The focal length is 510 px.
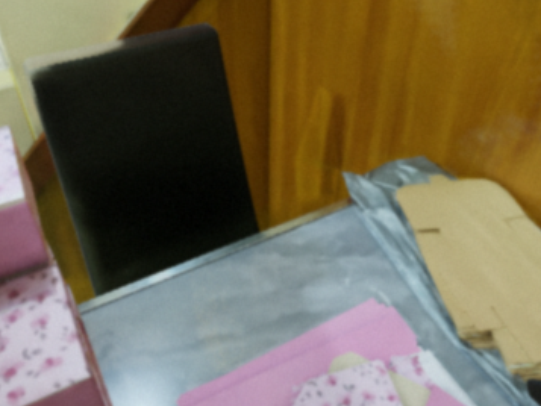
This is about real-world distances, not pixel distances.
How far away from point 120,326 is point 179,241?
0.931 feet

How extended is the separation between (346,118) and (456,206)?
39.6 centimetres

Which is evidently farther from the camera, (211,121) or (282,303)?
(211,121)

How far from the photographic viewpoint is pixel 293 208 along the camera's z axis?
1461mm

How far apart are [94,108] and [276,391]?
488mm

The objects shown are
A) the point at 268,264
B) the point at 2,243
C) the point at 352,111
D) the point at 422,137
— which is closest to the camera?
the point at 2,243

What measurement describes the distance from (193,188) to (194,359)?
1.165 ft

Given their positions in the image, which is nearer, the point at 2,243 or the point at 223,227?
the point at 2,243

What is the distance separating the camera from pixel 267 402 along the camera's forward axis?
53.9 centimetres

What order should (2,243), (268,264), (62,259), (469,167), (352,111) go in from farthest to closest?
(62,259) → (352,111) → (469,167) → (268,264) → (2,243)

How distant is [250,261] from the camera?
0.71m

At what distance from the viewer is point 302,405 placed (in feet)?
1.73

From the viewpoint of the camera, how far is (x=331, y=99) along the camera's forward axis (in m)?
1.12

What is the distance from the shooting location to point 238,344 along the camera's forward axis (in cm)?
60.9

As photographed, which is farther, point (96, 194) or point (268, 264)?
point (96, 194)

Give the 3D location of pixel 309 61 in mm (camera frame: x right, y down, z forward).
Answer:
(87, -318, 1142)

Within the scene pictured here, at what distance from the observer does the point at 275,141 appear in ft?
4.65

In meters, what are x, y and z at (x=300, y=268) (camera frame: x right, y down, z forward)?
(0.041, 0.090, 0.700)

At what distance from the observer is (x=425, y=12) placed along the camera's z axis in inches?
32.38

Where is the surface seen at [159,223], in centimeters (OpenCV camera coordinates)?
(-19.0, 3.5, 86.7)

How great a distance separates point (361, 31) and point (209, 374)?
0.69m

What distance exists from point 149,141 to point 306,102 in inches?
19.81

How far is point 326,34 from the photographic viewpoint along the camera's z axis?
1057mm
